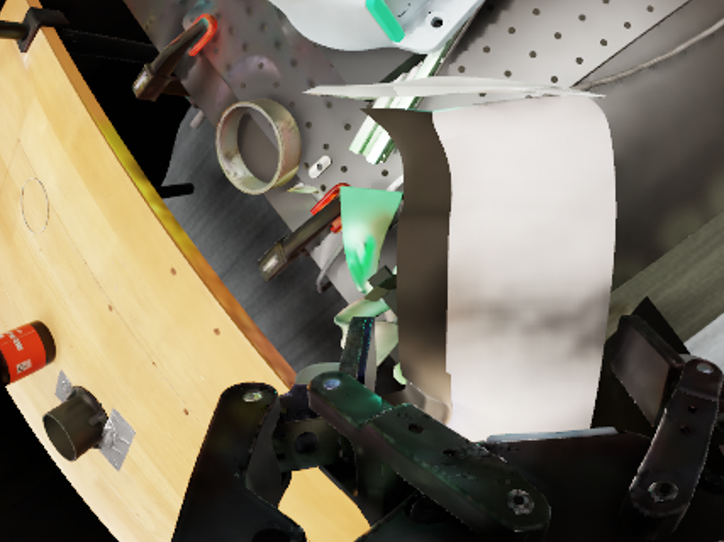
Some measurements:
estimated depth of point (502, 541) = 0.063 m.
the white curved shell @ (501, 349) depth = 0.167 m.
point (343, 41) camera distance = 0.305 m.
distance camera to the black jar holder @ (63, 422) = 0.543 m.
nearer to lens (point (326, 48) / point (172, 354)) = Point (326, 48).
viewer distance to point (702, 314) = 1.034 m.
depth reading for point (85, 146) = 0.492 m.
